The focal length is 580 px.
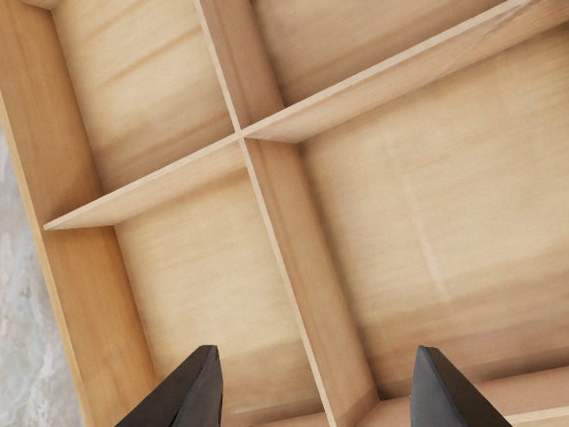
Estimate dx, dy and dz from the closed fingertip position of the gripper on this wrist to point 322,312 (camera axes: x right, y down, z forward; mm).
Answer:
(9, 8, 108)

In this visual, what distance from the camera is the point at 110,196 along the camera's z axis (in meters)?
0.231

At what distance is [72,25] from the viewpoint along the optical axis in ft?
0.952

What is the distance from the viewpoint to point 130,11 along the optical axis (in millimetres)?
271

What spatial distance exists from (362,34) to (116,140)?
0.132 m

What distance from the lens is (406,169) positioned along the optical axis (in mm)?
210

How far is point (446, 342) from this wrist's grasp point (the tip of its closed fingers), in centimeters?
12.4

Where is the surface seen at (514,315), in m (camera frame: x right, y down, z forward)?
(0.079, 0.035, 0.195)

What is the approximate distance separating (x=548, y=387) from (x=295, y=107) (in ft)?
0.384

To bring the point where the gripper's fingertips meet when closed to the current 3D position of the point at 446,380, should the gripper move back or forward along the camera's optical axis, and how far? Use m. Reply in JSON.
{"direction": "back", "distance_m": 0.018}

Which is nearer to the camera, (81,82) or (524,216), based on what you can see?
(524,216)

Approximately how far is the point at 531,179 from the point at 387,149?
0.052 meters

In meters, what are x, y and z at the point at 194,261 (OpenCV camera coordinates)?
(-0.041, 0.022, 0.262)

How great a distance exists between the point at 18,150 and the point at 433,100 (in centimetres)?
17.5

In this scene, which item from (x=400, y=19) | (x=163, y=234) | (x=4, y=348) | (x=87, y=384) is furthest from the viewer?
(x=4, y=348)

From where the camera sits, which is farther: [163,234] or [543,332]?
[163,234]

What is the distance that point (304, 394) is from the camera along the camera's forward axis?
238mm

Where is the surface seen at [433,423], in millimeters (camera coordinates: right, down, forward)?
(21, 29, 80)

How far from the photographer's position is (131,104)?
274 millimetres

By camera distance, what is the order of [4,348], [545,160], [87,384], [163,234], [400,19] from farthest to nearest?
[4,348] > [163,234] > [87,384] > [400,19] > [545,160]

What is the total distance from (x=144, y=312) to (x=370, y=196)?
0.421ft

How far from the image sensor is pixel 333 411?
19.0 centimetres

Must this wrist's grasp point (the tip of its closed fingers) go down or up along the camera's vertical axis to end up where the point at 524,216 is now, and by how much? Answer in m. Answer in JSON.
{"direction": "up", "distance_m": 0.026}

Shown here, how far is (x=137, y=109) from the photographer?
273 millimetres

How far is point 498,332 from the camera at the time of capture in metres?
0.198

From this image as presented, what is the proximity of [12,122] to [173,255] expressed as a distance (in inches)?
3.56
